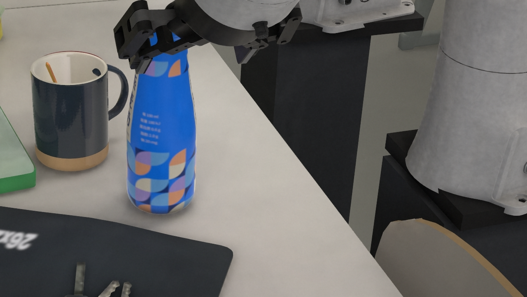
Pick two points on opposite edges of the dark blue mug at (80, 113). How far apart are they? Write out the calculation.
True size ≈ 12.5 cm
Edges: (77, 52), (84, 169)
Size in the image = √((84 − 77)² + (169 − 52)²) = 117 px
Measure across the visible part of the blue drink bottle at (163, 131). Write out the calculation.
True size ≈ 6.7 cm
Edges: (126, 131), (196, 131)
Size in the image = 196 − 126 = 70 px
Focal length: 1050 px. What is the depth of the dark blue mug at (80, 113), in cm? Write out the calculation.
Depth = focal length × true size / size in the image = 1050 × 12.5 / 117 = 112.2 cm
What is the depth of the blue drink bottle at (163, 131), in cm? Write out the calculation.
Depth = focal length × true size / size in the image = 1050 × 6.7 / 70 = 100.5 cm
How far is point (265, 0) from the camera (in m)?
0.703
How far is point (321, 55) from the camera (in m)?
1.461
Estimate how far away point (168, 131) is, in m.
0.983
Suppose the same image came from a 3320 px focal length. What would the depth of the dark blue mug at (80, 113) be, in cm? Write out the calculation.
Depth = focal length × true size / size in the image = 3320 × 12.5 / 117 = 354.7 cm
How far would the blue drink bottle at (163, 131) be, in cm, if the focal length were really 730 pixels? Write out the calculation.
Depth = focal length × true size / size in the image = 730 × 6.7 / 70 = 69.9 cm
